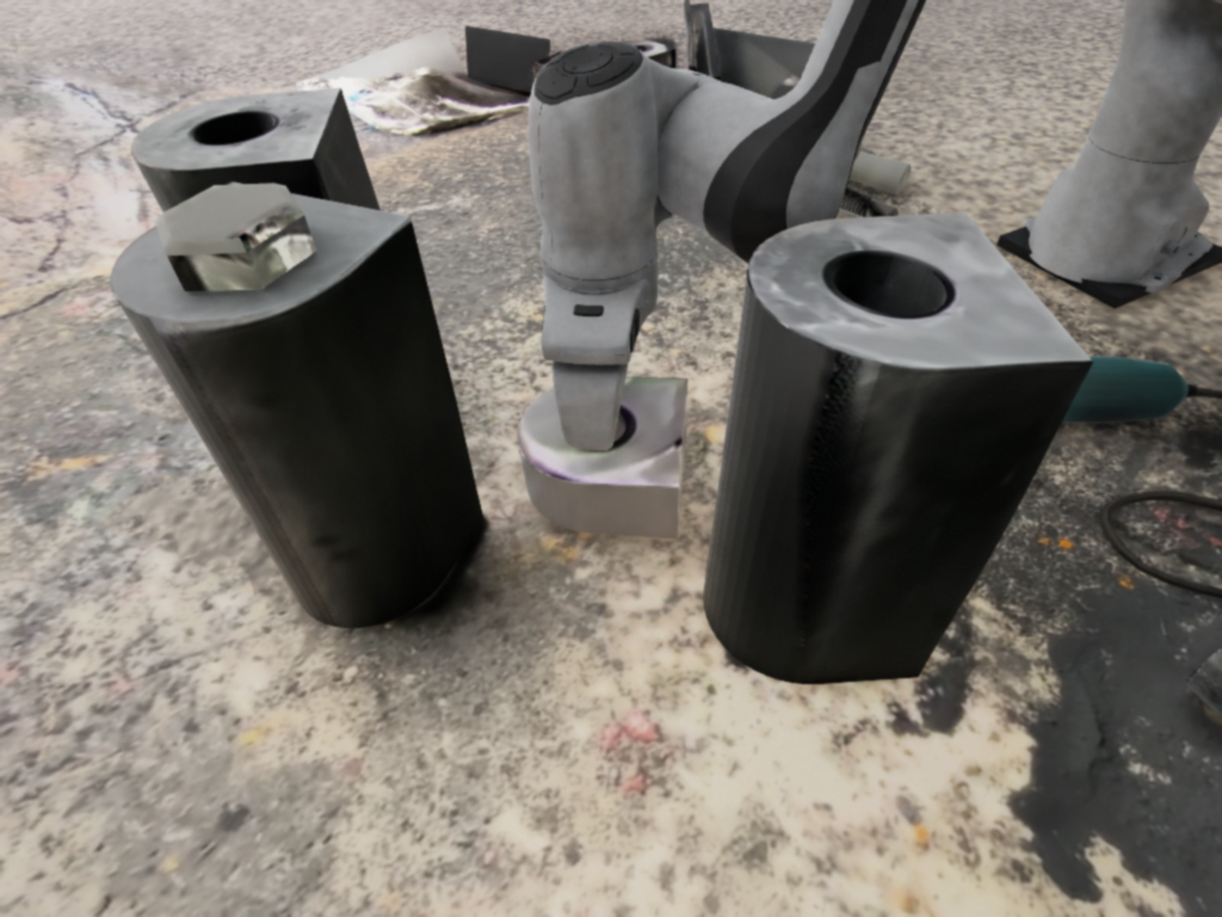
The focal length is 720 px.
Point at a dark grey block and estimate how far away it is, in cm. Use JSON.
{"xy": [319, 380], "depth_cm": 41.6}
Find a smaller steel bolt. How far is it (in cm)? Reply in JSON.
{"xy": [271, 223], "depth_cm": 38.3}
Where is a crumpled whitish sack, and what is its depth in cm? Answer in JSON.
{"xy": [405, 87], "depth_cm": 139.0}
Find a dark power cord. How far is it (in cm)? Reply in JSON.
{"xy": [1105, 528], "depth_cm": 60.3}
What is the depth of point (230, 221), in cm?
38.2
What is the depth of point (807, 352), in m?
0.335
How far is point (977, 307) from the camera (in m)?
0.351
